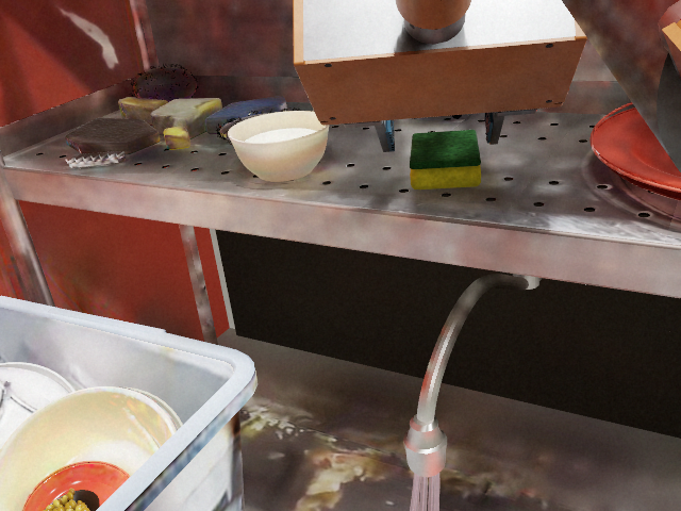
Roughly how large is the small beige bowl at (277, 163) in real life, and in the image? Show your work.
Actual span ≈ 7.8 cm
Edges: (236, 153), (326, 140)
Apparent span = sqrt((326 - 236)^2 + (153 - 140)^2) = 91 px
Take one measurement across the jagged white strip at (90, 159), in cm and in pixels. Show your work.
Actual span ≈ 5.6 cm
Edges: (67, 162), (125, 155)
Apparent span = sqrt((125 - 67)^2 + (162 - 155)^2) = 58 px
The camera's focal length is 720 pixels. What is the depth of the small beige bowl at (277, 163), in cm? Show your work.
Depth = focal length * actual span / apparent span = 720 * 7.8 / 91 = 61.7 cm
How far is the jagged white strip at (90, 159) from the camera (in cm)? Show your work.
Depth = focal length * actual span / apparent span = 720 * 5.6 / 58 = 69.5 cm
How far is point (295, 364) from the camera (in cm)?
114.2
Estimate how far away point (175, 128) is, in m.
0.761
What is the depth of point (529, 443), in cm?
93.1
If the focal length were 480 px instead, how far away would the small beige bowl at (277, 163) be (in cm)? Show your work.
Depth = focal length * actual span / apparent span = 480 * 7.8 / 91 = 41.1 cm
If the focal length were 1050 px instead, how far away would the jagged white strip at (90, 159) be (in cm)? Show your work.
Depth = focal length * actual span / apparent span = 1050 * 5.6 / 58 = 101.4 cm
